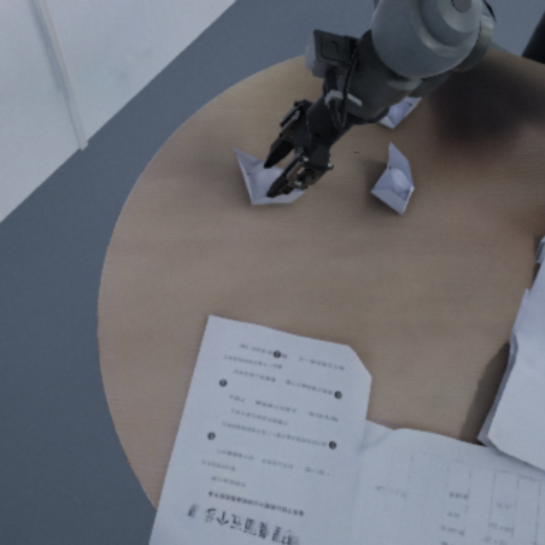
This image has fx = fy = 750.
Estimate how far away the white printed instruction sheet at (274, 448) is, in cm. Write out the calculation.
True size ≈ 20.4 cm
Edges: (178, 429), (357, 465)
Apparent size = √((357 - 178)² + (465 - 429)²) = 183 px
Distance from the camera = focal length × true size / apparent size = 750 × 20.4 / 183 = 83.6 cm
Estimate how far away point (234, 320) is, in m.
0.920
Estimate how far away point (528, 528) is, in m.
0.805
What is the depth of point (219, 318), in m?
0.917
